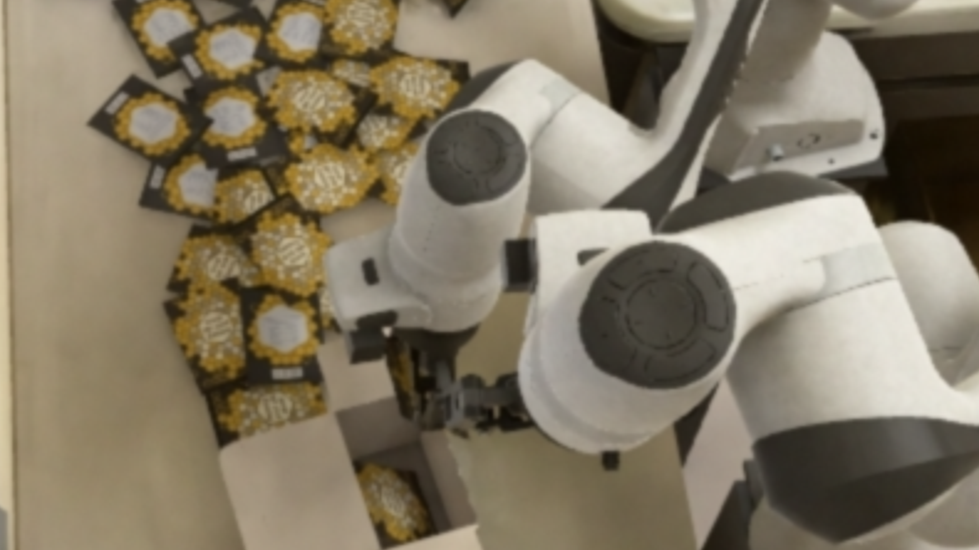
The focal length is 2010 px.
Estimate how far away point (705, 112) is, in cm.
138.6
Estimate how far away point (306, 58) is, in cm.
203.5
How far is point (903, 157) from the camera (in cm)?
250.7
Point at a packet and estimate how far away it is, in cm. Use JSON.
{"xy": [355, 179], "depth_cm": 195.6}
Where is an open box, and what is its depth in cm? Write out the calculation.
Pixel: (283, 491)
Endpoints: (235, 519), (453, 453)
Size in pixels = √((453 - 235)² + (519 - 453)²) = 228 px
Actual size ≈ 19.8 cm
Distance from the camera = focal length × actual size / size in pixels = 2010 × 19.8 / 228 = 174.6 cm
